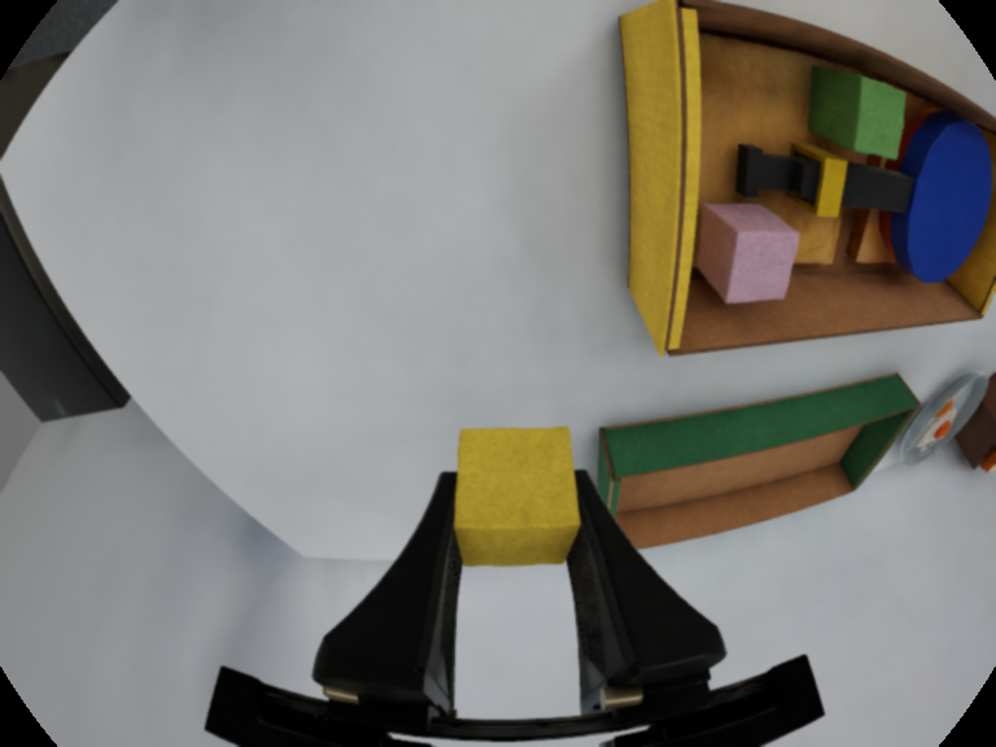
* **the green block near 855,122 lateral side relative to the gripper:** right
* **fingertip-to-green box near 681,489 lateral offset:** 17.3 cm right
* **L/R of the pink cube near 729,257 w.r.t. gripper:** right
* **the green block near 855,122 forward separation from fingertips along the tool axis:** 4.7 cm
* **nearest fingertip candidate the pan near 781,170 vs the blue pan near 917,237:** the pan
